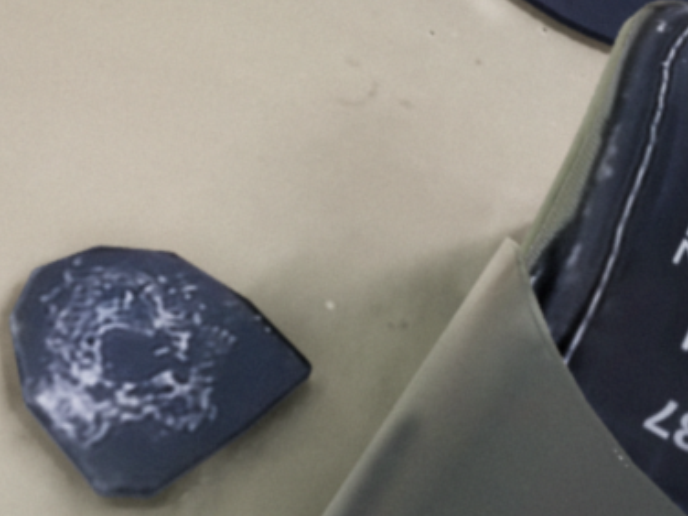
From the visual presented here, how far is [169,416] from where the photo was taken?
0.437ft

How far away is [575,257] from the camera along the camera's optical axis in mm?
110

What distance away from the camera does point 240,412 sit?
0.136m

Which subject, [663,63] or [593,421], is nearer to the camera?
[593,421]

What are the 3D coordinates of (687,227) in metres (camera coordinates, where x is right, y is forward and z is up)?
(0.052, 0.110, 0.005)

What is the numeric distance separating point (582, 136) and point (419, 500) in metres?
0.066

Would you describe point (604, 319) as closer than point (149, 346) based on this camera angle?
Yes

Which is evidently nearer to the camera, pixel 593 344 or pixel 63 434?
pixel 593 344

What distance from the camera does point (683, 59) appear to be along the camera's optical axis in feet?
0.417

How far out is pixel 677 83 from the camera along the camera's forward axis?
0.123m

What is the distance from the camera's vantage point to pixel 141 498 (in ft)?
0.418

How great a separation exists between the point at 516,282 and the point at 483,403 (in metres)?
0.017

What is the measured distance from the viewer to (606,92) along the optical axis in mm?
121

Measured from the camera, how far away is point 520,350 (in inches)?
3.23

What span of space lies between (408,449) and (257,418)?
0.055 m

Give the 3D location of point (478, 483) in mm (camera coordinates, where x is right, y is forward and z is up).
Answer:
(13, 75, -23)

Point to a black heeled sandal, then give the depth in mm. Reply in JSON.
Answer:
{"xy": [628, 498], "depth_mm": 67}

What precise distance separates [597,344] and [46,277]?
0.312ft
